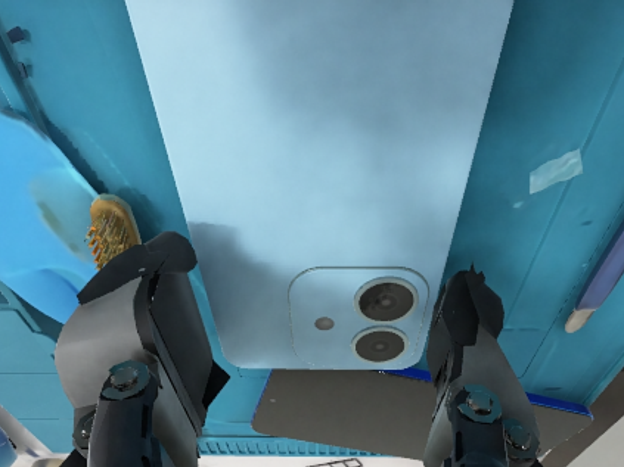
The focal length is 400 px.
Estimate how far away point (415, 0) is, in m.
0.076
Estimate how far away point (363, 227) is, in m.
0.111
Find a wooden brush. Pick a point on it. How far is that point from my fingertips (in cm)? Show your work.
Where the fingertips would meet: pixel (320, 277), depth ≈ 13.2 cm
Wooden brush: pixel (114, 209), depth ≈ 11.7 cm
Ahead = object depth − fingertip depth = 11.7 − 13.2 = -1.5 cm
Right of the fingertips ≈ -6.1 cm
Down from the fingertips ≈ -2.0 cm
Distance = √(ahead² + right² + down²) = √((-1.5)² + (-6.1)² + (-2.0)²) = 6.6 cm
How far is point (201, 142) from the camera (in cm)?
9.5
